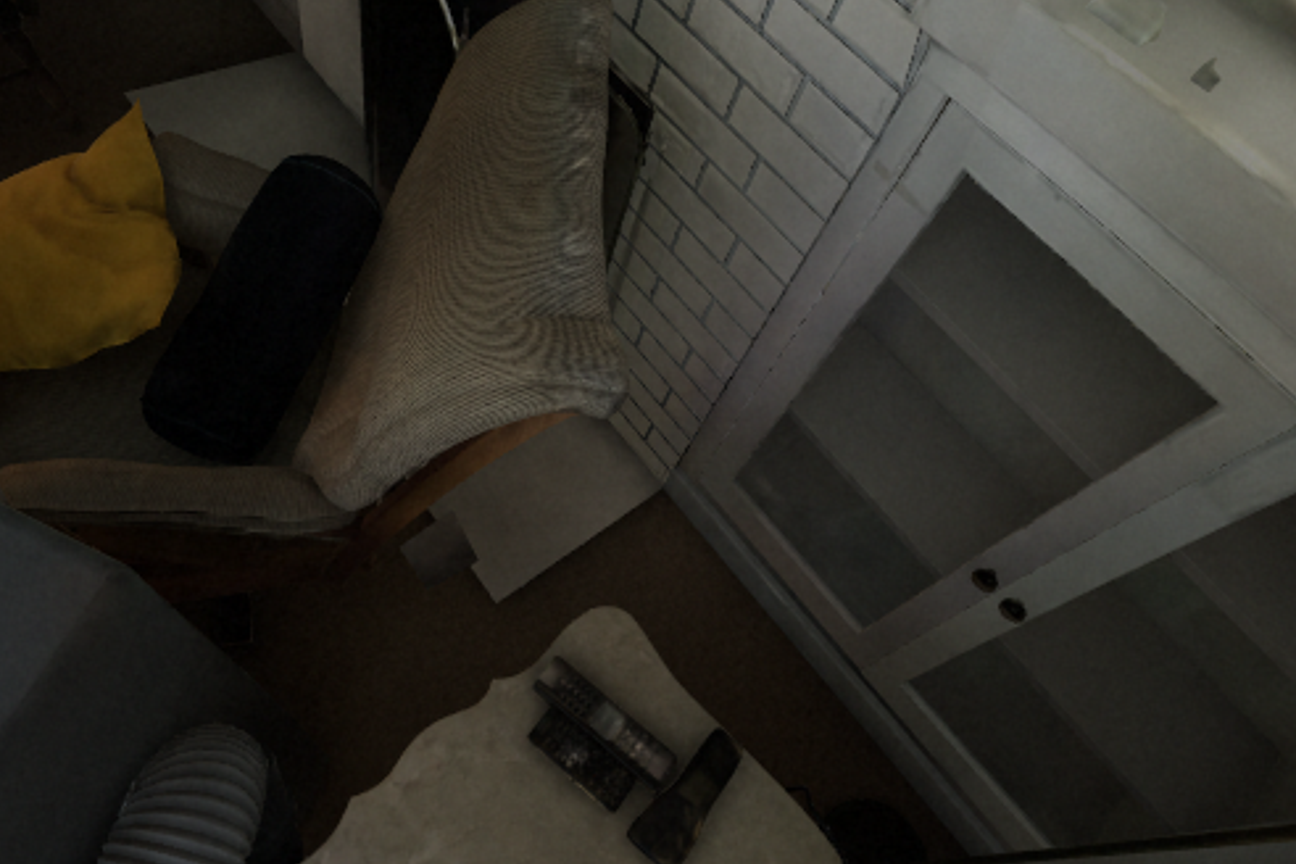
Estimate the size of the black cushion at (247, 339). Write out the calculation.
Actual size ~ 43.9 cm
Edges: (187, 451), (342, 163)
Apparent size = sqrt((342 - 187)**2 + (451 - 163)**2) = 327 px
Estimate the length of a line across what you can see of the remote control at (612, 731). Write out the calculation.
Actual size ~ 18.5 cm
Edges: (542, 671), (665, 776)
Apparent size = sqrt((665 - 542)**2 + (776 - 671)**2) = 162 px
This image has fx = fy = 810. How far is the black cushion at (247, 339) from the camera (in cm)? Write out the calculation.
Distance from the camera = focal length * actual size / apparent size = 810 * 43.9 / 327 = 108.7 cm
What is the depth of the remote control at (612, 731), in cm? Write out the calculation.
Distance from the camera = focal length * actual size / apparent size = 810 * 18.5 / 162 = 92.5 cm
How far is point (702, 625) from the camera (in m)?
1.67
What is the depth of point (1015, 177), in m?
0.91
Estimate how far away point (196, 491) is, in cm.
95.9
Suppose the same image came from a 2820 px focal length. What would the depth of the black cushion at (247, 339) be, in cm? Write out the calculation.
Distance from the camera = focal length * actual size / apparent size = 2820 * 43.9 / 327 = 378.6 cm
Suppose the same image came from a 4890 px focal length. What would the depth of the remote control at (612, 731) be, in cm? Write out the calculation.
Distance from the camera = focal length * actual size / apparent size = 4890 * 18.5 / 162 = 558.4 cm
